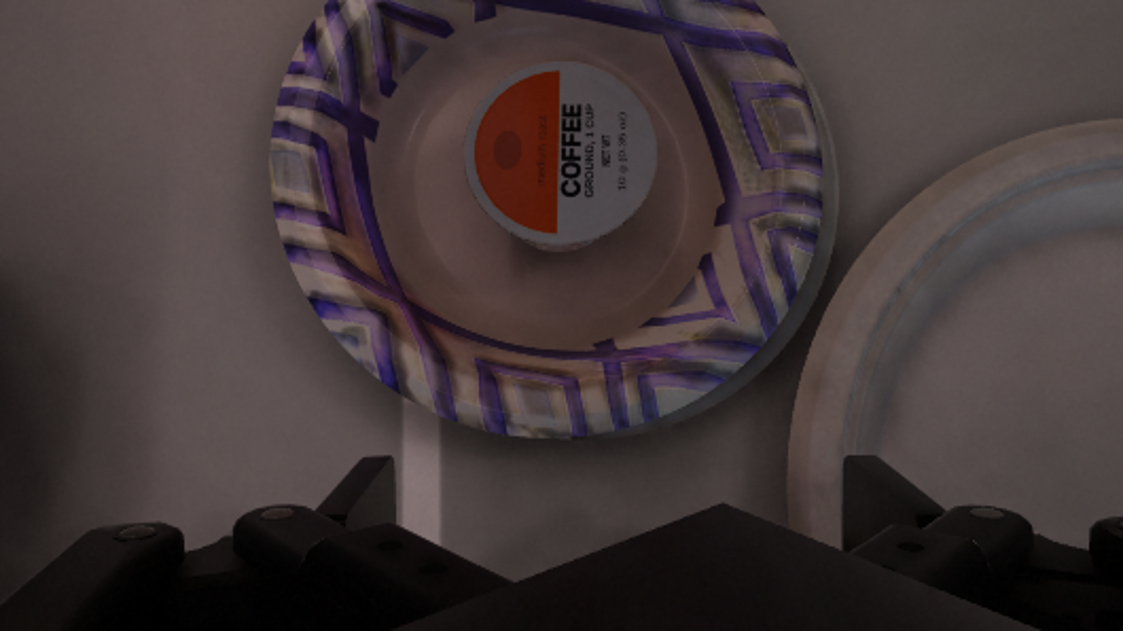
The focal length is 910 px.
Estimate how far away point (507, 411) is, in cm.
23.3
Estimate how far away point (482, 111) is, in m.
0.235
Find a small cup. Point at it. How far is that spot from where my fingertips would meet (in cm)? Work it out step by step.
Where the fingertips would meet: pixel (616, 490), depth ≈ 18.7 cm
Small cup: pixel (543, 176), depth ≈ 23.1 cm
Ahead = object depth - fingertip depth = 23.1 - 18.7 = 4.4 cm
Right of the fingertips ≈ -1.7 cm
Down from the fingertips ≈ -6.8 cm
Total distance = √(ahead² + right² + down²) = √(4.4² + (-1.7)² + (-6.8)²) = 8.3 cm
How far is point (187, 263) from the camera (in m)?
0.273
